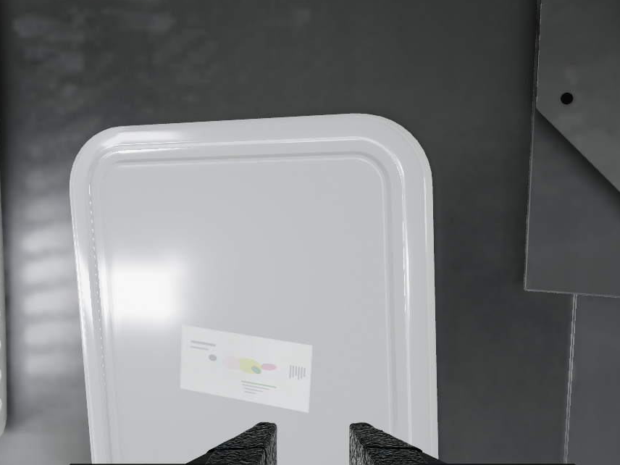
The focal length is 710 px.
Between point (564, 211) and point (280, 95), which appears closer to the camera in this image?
point (564, 211)

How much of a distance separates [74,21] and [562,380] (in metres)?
0.24

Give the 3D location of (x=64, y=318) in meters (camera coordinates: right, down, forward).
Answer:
(-0.113, 0.040, 0.323)

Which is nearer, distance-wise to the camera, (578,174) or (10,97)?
(578,174)

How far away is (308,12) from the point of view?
26.8cm

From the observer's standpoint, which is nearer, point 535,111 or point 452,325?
point 535,111

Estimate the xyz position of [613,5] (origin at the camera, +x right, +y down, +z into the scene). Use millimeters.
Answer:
(95, -71, 222)

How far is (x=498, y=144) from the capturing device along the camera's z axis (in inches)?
10.00

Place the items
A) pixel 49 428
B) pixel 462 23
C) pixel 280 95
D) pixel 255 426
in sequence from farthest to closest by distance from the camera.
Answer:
1. pixel 49 428
2. pixel 280 95
3. pixel 462 23
4. pixel 255 426

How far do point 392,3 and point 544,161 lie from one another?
3.13 inches

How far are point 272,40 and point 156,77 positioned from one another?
2.11 inches

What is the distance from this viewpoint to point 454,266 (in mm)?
265

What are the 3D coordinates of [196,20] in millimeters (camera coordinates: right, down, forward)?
(-46, -86, 283)

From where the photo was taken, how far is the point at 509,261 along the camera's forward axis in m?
0.26

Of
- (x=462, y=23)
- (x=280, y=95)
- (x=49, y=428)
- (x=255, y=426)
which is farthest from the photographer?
(x=49, y=428)

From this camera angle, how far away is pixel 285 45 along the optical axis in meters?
0.27

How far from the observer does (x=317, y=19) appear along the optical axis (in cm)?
26.8

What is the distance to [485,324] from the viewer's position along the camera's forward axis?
264 millimetres

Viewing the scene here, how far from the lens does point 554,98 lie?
0.756 feet

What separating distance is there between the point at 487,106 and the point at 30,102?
198 mm

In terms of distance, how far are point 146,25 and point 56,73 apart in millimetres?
49

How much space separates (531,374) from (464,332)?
0.03 meters

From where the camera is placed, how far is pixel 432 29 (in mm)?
255
